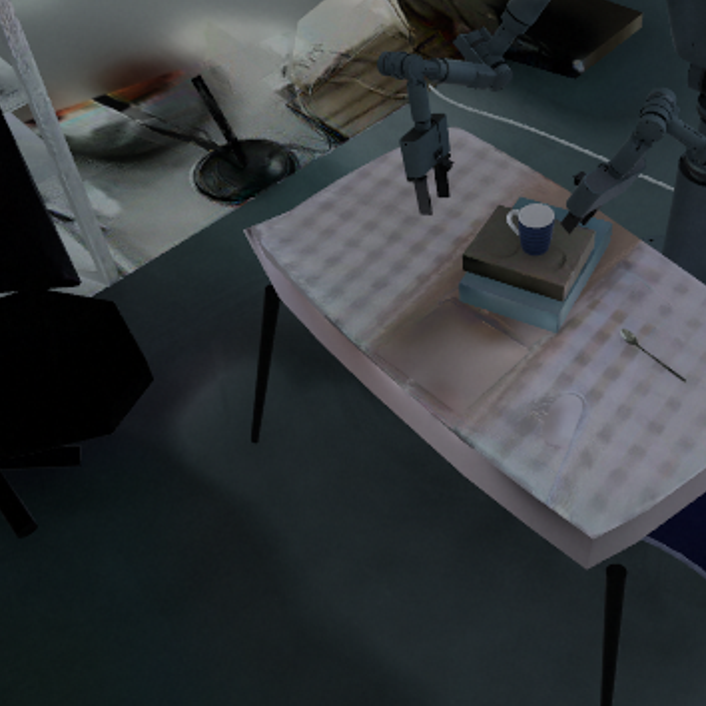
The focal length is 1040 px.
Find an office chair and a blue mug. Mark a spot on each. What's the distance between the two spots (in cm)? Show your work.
Office chair: pixel (30, 355), depth: about 271.4 cm
Blue mug: pixel (539, 226), depth: about 228.0 cm
Difference in the image plane: about 129.5 cm
Depth difference = 271.4 - 228.0 = 43.4 cm
Total distance = sqrt(difference in the image plane^2 + depth difference^2) = sqrt(129.5^2 + 43.4^2) = 136.6 cm
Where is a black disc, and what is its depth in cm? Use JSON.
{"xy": [244, 180], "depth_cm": 384.7}
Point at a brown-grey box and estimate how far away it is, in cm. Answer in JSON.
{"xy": [513, 264], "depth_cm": 226.0}
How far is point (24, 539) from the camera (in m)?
2.95
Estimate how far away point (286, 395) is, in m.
3.21
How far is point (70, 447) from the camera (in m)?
3.03
